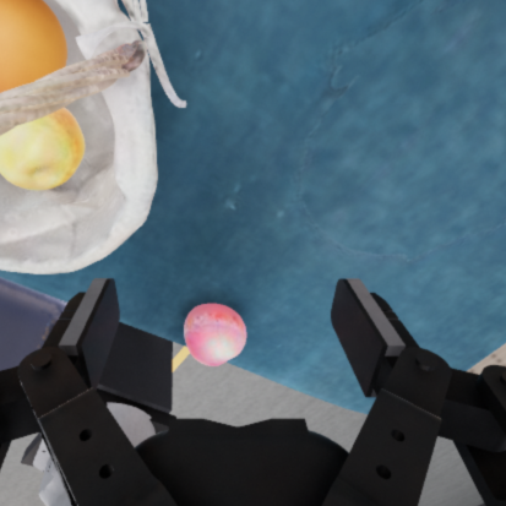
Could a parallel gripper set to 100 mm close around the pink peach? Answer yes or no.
yes

